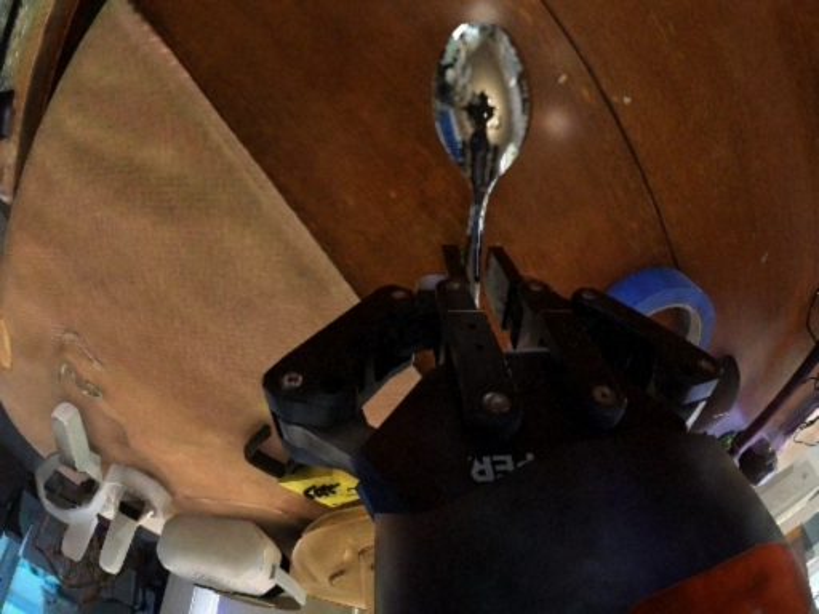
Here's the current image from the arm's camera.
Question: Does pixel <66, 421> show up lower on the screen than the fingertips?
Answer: Yes.

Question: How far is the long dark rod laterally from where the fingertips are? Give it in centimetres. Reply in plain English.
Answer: Seen from the wrist camera, the long dark rod is offset from the fingertips by 43 centimetres right.

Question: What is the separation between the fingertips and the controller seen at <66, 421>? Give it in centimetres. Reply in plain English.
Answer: The Euclidean distance from the gripper fingertips to the controller seen at <66, 421> is 41 centimetres.

